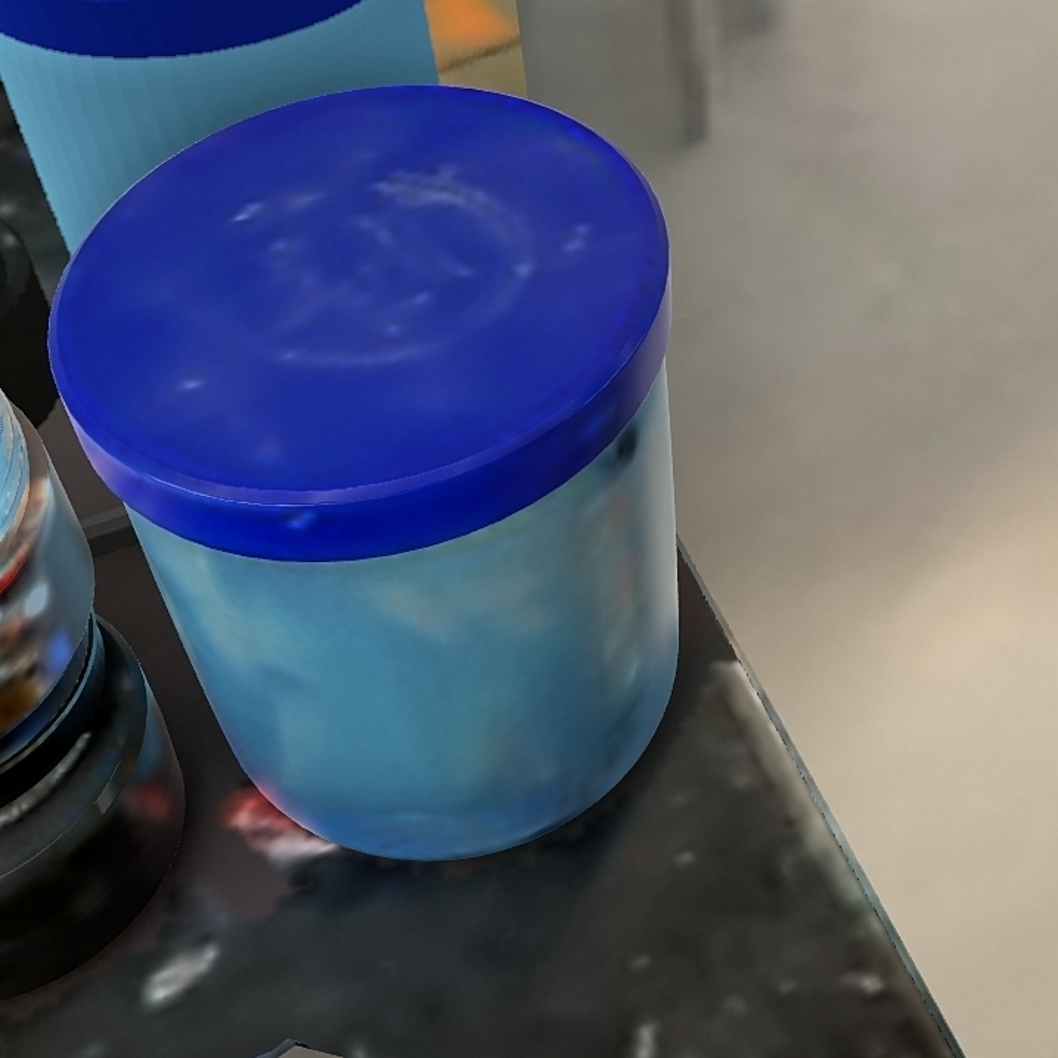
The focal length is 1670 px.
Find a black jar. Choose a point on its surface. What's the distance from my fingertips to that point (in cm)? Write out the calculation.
Where the fingertips would meet: at (712, 1036), depth ≈ 13.0 cm
Black jar: at (73, 847), depth ≈ 32.6 cm
Forward = object depth - fingertip depth = 32.6 - 13.0 = 19.6 cm
Right of the fingertips ≈ -12.9 cm
Down from the fingertips ≈ 3.7 cm
Straight-line distance = √(forward² + right² + down²) = √(19.6² + (-12.9)² + 3.7²) = 23.8 cm
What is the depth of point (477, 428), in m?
0.278
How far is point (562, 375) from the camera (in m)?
0.286
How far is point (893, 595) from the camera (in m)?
0.634
